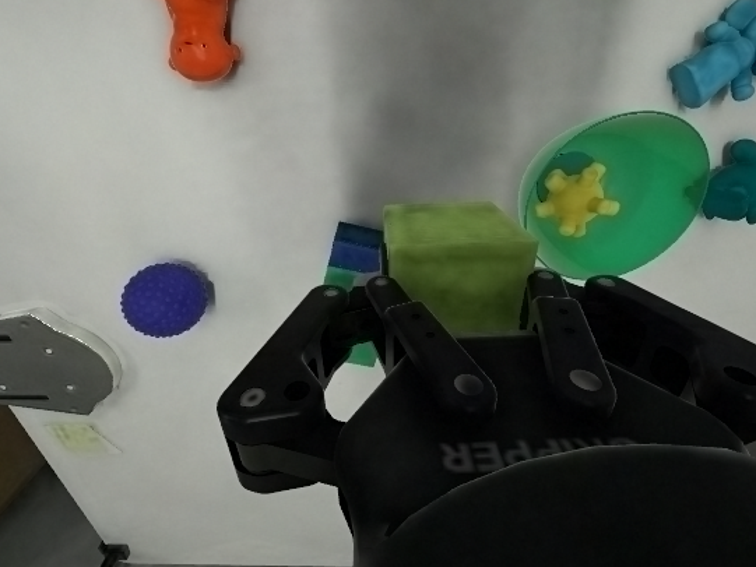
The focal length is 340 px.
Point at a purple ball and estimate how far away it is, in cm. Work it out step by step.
Location: (160, 303)
Opposite edges: (164, 264), (164, 337)
Span in the image = 337 - 264 = 73 px
True span ~ 8.1 cm
Depth = focal length * true span / span in the image = 340 * 8.1 / 73 = 37.7 cm
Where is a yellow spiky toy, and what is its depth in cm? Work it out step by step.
Location: (583, 205)
Opposite edges: (562, 171), (585, 231)
Span in the image = sqrt((585 - 562)**2 + (231 - 171)**2) = 64 px
True span ~ 6.5 cm
Depth = focal length * true span / span in the image = 340 * 6.5 / 64 = 34.5 cm
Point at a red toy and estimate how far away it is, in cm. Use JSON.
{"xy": [193, 4], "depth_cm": 26.6}
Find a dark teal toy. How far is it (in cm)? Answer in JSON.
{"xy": [739, 187], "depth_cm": 31.5}
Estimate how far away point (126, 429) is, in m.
0.556
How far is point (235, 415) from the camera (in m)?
0.074
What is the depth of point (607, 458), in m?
0.038
